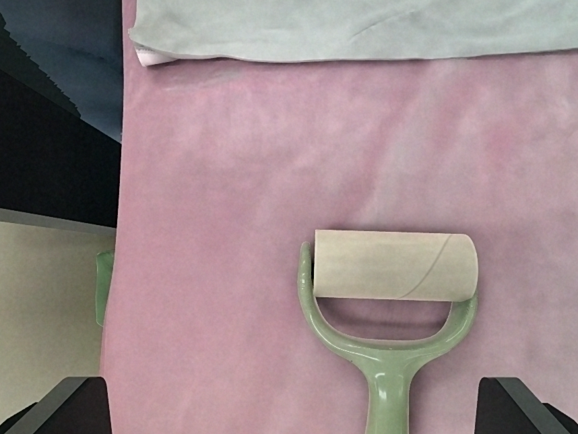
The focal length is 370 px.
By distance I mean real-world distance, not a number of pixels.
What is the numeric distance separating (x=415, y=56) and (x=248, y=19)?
0.426 feet

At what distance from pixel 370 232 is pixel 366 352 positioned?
0.074 metres

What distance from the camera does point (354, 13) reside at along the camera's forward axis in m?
0.281

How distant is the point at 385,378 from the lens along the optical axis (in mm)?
213

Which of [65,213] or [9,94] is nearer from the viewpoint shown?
[9,94]

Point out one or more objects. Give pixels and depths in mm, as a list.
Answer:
- paper roll [420, 265]: 217 mm

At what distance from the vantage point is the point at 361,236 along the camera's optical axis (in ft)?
0.755

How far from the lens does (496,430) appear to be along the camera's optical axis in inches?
2.90

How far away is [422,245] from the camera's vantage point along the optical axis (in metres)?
0.223

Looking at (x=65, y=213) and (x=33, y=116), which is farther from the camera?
(x=65, y=213)

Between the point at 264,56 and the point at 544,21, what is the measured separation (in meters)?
0.215

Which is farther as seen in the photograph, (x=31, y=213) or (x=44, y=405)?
(x=31, y=213)

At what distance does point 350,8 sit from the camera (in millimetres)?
280

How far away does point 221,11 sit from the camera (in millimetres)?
288

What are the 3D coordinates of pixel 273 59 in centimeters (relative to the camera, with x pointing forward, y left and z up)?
(28.0, 1.1, 11.8)

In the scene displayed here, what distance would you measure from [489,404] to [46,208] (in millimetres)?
516

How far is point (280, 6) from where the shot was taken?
0.284m

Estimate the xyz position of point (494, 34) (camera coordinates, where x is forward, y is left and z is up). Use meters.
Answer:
(0.274, -0.157, 0.139)
